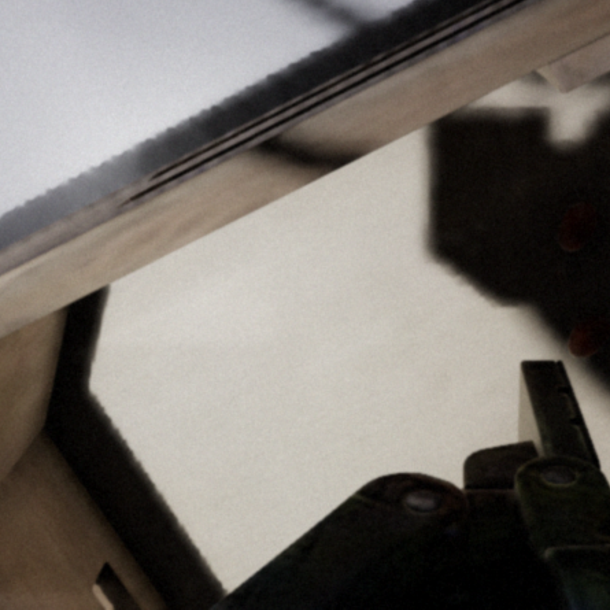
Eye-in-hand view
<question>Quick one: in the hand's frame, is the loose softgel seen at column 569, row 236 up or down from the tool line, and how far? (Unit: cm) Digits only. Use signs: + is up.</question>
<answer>2.3</answer>
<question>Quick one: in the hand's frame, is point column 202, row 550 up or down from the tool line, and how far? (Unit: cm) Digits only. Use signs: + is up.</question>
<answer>-5.4</answer>
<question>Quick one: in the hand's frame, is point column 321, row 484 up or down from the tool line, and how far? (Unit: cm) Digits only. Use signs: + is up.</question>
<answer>-3.7</answer>
